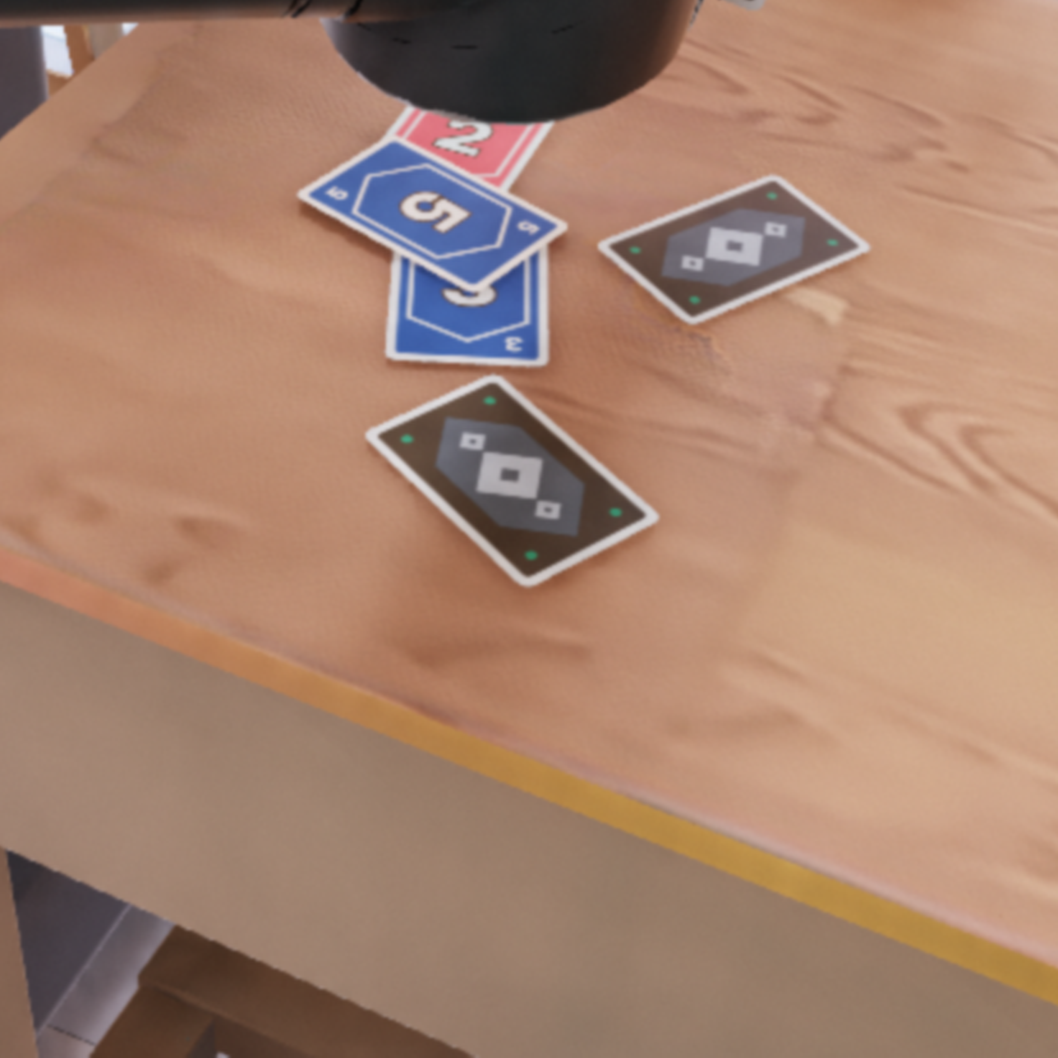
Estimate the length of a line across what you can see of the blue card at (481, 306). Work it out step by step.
True span ≈ 5.3 cm
Opposite edges: (389, 306), (546, 306)
Span in pixels = 546 − 389 = 157 px
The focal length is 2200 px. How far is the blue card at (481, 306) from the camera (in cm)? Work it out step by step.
Distance = focal length × true span / span in pixels = 2200 × 5.3 / 157 = 74.3 cm
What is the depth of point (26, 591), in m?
0.664
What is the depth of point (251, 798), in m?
0.680
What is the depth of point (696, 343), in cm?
73.9
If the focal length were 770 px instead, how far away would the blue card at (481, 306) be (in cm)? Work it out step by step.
Distance = focal length × true span / span in pixels = 770 × 5.3 / 157 = 26.0 cm
